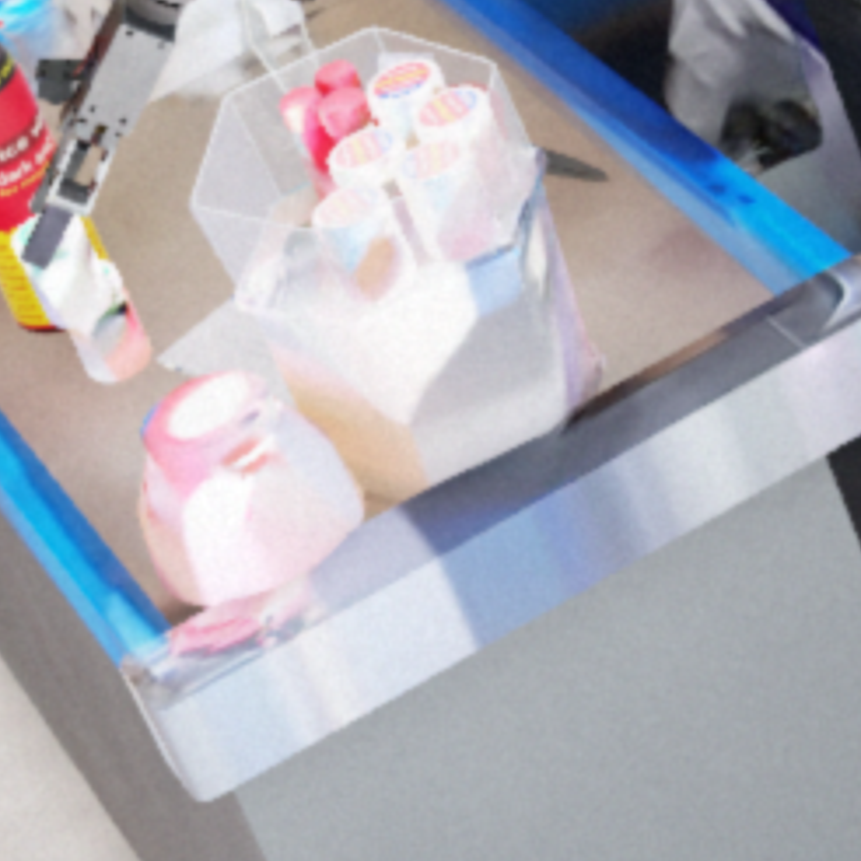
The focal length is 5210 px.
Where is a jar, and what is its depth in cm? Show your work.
Position in the image: (292, 509)
Edge pixels: (150, 553), (346, 465)
Size in the image = √((346 − 150)² + (553 − 465)²) = 215 px
Real size ≈ 14.5 cm
Distance = focal length × real size ÷ size in the image = 5210 × 14.5 ÷ 215 = 351.4 cm
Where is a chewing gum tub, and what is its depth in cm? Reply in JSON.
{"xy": [75, 295], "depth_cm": 369.8}
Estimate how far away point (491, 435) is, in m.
3.496
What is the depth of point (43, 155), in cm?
385.6
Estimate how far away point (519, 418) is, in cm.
349.3
